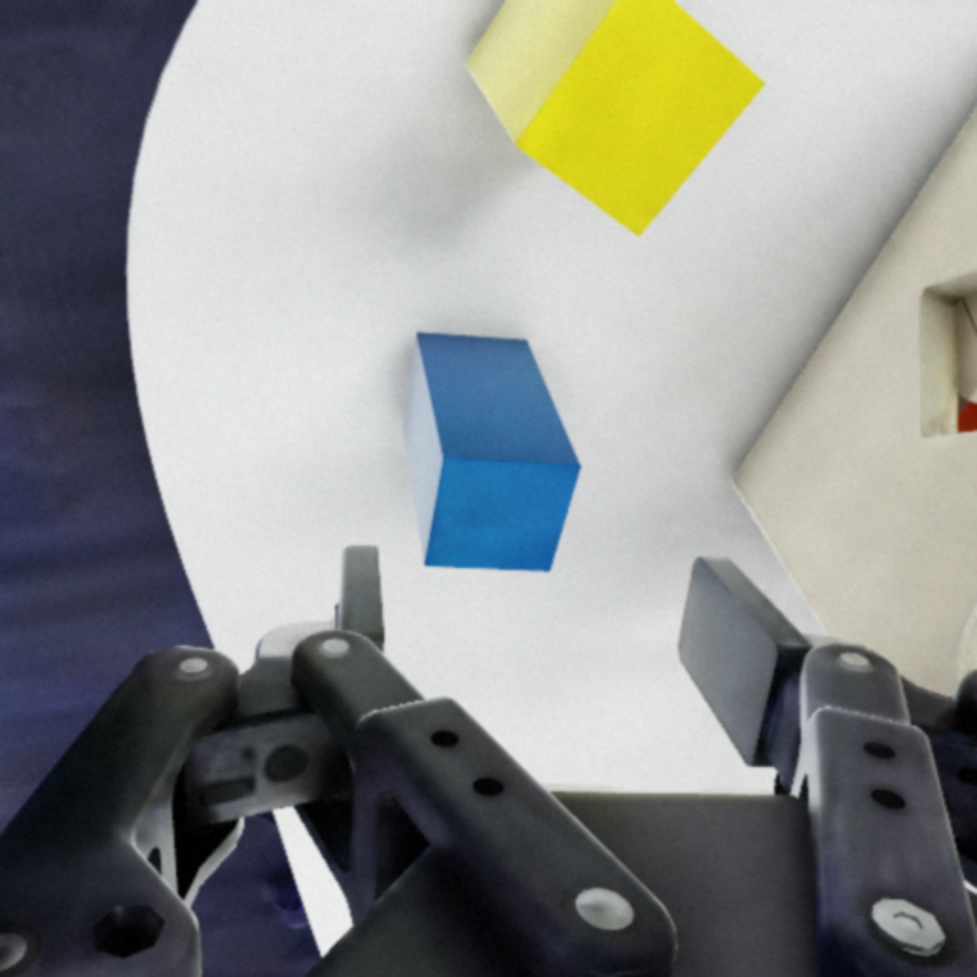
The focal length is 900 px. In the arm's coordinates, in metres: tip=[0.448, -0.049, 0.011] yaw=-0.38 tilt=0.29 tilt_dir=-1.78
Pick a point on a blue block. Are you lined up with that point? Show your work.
Blue block: at (481, 434)
Where the gripper would land: (508, 513)
Gap right in the picture ≈ -0.005 m
Gap up in the picture ≈ 0.013 m
Picture right, in the arm's axes = (cos(yaw), sin(yaw)) = (cos(-0.38), sin(-0.38)) = (0.929, -0.371)
Picture up, in the arm's axes = (-sin(yaw), cos(yaw)) = (0.371, 0.929)
Move = gap right × picture right + gap up × picture up = -0.005 × (0.929, -0.371) + 0.013 × (0.371, 0.929) = (0.000, 0.014) m
Target = tip + move = (0.448, -0.049) + (0.000, 0.014) = (0.448, -0.035) m
Distance to move = √(0.000² + 0.014²) = 0.014 m
Lined up (within 0.02 m)? 0.014 < 0.02, so yes
